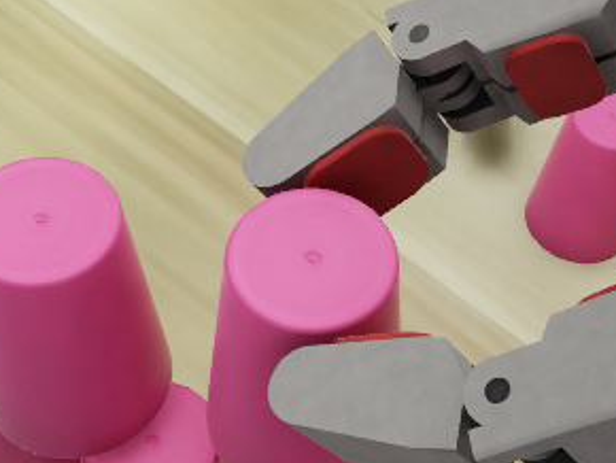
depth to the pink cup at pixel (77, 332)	338 mm
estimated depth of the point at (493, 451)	254 mm
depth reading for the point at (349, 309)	296 mm
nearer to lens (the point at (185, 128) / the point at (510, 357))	the point at (510, 357)
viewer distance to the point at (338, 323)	293 mm
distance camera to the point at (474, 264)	636 mm
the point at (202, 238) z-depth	641 mm
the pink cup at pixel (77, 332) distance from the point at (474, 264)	333 mm
